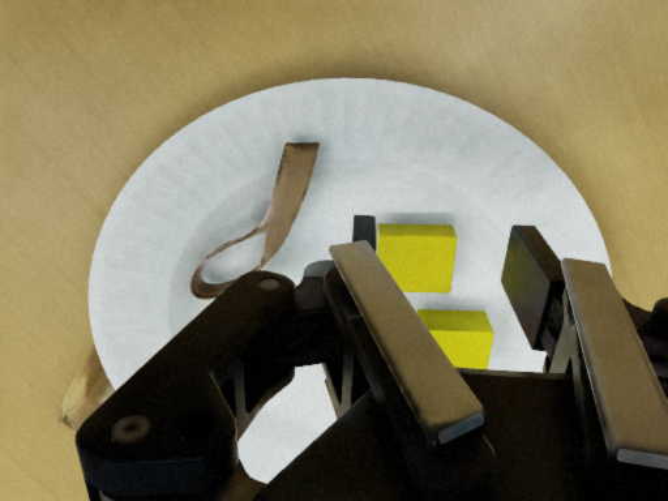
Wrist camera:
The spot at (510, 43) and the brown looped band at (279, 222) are 111 mm apart.
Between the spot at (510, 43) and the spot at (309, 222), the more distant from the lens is the spot at (309, 222).
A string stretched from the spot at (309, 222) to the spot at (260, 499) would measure 161 mm.
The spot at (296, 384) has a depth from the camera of 268 mm.
